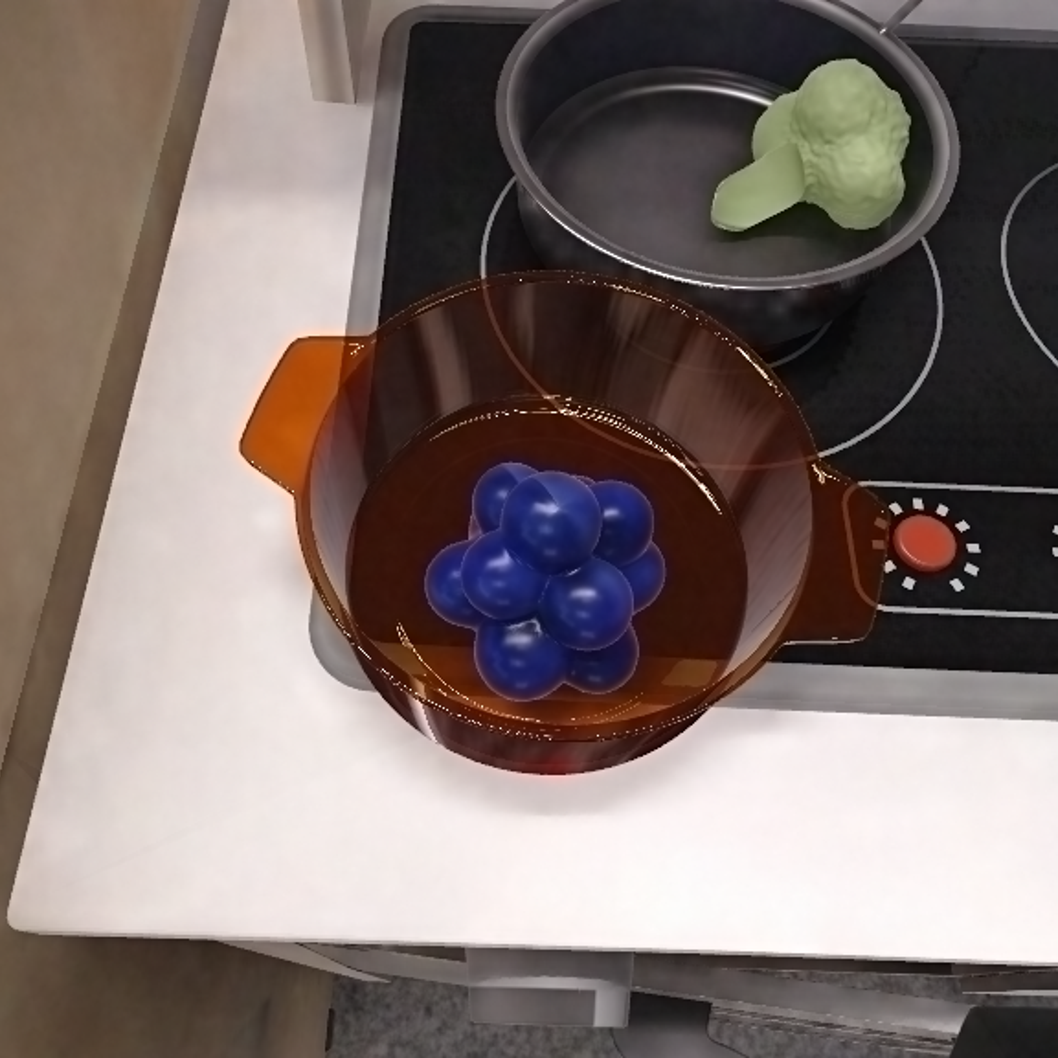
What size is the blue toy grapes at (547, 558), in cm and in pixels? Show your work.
Actual size ≈ 4.1 cm
Opposite edges: (522, 701), (563, 473)
Size in pixels = √((563 − 522)² + (701 − 473)²) = 232 px
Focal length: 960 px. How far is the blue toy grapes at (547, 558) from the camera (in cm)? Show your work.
Depth = focal length × actual size ÷ size in pixels = 960 × 4.1 ÷ 232 = 17.0 cm
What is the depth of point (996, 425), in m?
0.208
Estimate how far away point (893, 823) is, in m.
0.174
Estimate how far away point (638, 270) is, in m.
0.194
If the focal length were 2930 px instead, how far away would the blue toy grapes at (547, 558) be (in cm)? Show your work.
Depth = focal length × actual size ÷ size in pixels = 2930 × 4.1 ÷ 232 = 51.8 cm
